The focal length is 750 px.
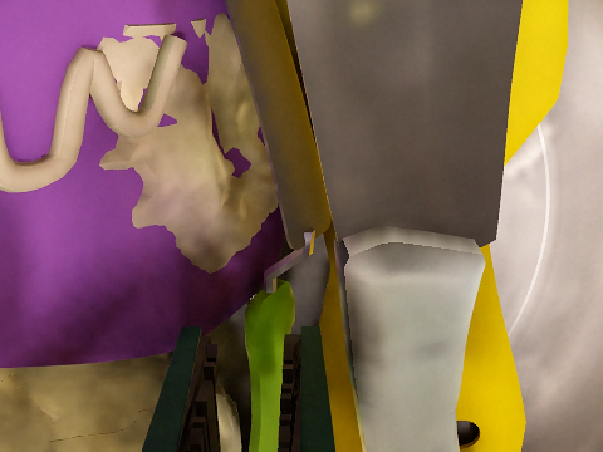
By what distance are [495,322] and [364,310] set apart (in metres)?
0.08

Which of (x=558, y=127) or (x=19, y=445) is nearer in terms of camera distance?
(x=19, y=445)

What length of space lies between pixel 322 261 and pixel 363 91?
0.09 metres

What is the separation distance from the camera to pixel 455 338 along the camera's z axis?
5.51 inches

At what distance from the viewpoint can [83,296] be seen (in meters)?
0.14

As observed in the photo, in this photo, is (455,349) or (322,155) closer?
(322,155)

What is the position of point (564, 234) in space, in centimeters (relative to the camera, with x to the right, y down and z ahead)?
(7.2, 0.2, 20.4)

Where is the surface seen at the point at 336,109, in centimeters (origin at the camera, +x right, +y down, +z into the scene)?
(0.5, -1.7, 10.8)

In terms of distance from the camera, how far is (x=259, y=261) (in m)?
0.18

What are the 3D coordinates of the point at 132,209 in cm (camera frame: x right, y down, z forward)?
(-3.2, -0.3, 14.3)

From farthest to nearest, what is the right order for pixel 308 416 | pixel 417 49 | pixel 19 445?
pixel 19 445 > pixel 308 416 > pixel 417 49

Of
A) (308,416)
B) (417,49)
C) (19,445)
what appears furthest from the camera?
(19,445)

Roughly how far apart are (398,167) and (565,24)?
0.247 ft

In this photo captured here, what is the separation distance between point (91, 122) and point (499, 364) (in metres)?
0.12

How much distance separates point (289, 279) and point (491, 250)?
56 mm

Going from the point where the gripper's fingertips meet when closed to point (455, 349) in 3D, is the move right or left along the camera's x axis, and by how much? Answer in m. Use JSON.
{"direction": "right", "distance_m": 0.040}

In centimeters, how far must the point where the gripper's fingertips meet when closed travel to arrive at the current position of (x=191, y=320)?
1.8

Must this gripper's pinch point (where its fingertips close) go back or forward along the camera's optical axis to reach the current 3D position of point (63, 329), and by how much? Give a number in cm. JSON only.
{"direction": "back", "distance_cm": 2.5}

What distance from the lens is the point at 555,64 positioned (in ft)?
0.56

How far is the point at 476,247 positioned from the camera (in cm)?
13.2

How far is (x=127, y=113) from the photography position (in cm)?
13.4

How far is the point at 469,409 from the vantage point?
0.668ft

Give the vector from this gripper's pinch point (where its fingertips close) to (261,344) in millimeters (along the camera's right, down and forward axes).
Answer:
(1, -5, 11)

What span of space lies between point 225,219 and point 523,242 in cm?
8.8

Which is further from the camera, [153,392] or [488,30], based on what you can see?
[153,392]

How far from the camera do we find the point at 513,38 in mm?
108

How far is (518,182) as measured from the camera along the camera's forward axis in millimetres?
198
